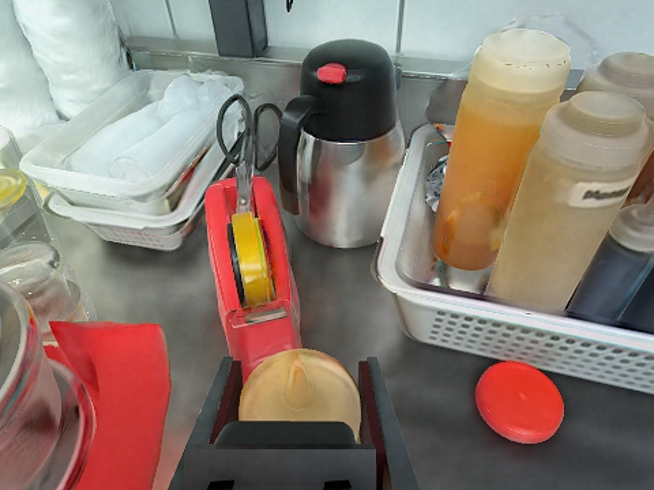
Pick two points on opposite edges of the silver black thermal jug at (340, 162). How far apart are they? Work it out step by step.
Real span ≈ 21.0 cm
Opposite edges: (340, 39), (340, 247)
Apparent span = 247 − 39 = 208 px
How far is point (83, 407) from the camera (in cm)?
29.2
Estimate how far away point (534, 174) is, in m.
0.297
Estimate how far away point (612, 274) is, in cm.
32.7
